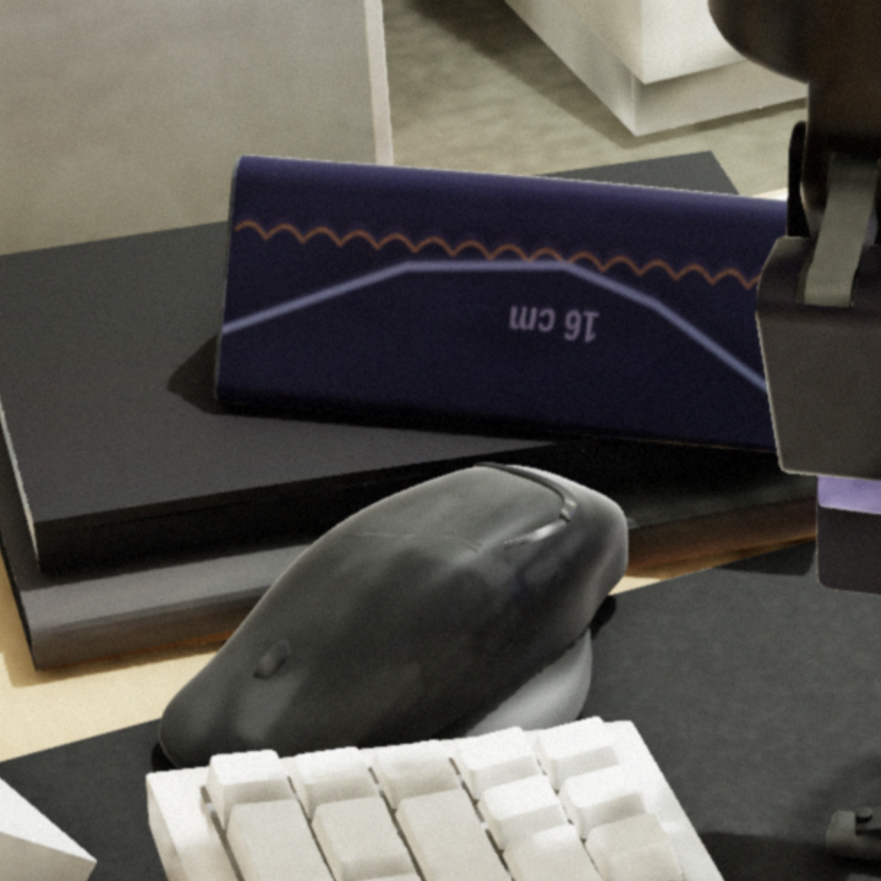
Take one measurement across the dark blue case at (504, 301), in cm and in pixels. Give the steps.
Physical size: about 6.5 cm
Endpoints: (493, 427), (516, 174)
Size in pixels = sqrt((516 - 493)^2 + (427 - 174)^2) = 254 px
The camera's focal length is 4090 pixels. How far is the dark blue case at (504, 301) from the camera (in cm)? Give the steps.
Distance = focal length * physical size / size in pixels = 4090 * 6.5 / 254 = 104.7 cm
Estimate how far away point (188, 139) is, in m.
1.26
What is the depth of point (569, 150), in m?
2.84
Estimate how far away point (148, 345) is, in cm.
108.6
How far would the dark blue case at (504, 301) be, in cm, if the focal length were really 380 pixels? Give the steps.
Distance = focal length * physical size / size in pixels = 380 * 6.5 / 254 = 9.7 cm
